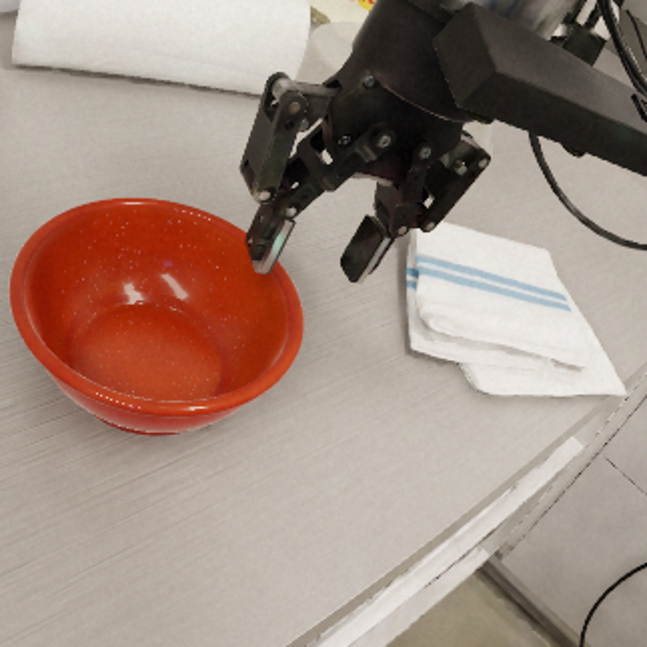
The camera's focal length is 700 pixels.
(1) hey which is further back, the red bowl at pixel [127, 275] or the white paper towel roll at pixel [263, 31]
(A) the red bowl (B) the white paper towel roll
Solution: (B)
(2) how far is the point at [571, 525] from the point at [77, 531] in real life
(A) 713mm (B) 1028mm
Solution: (B)
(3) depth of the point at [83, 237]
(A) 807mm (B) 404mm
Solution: (B)
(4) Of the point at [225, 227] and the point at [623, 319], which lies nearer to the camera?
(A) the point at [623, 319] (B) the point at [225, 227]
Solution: (B)
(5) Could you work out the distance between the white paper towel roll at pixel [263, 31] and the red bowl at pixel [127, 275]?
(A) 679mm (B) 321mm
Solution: (B)
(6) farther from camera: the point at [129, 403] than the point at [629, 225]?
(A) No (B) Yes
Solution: (A)
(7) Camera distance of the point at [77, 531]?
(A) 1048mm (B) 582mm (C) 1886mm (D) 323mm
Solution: (D)
